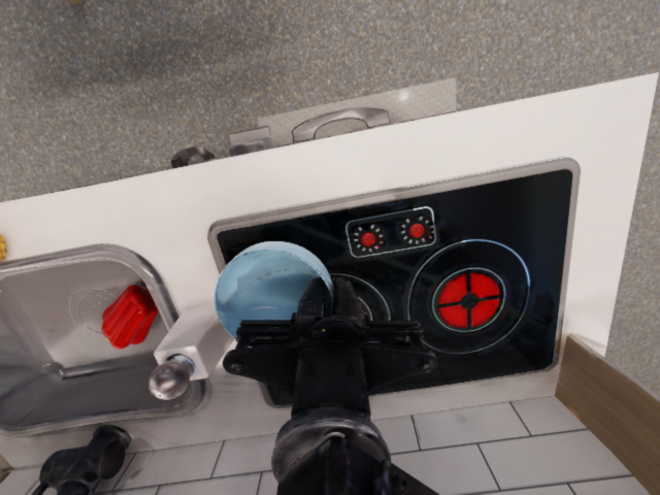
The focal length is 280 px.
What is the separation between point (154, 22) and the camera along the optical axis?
2.116 ft

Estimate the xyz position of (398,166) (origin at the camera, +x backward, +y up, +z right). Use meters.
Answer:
(-0.217, 0.063, 0.053)

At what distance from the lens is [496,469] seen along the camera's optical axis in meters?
0.246

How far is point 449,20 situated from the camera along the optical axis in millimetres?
645

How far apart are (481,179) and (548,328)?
0.534ft

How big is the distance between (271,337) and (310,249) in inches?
3.79

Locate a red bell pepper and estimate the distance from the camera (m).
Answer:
[134, 322], 0.287 m

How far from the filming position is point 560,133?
209 mm

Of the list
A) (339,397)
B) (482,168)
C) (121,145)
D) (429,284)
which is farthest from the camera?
(121,145)

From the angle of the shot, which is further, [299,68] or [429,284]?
[299,68]

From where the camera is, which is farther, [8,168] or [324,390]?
[8,168]

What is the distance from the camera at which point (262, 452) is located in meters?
0.299

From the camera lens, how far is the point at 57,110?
0.708 m

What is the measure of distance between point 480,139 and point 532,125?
0.126 ft

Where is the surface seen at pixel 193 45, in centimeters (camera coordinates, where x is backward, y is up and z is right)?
(-66.1, 47.5, -32.2)

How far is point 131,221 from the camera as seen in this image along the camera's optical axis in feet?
0.759

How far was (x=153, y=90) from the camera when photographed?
2.272 ft

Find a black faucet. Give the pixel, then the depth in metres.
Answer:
(51, 461), 0.285 metres

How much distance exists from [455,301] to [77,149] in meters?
0.967
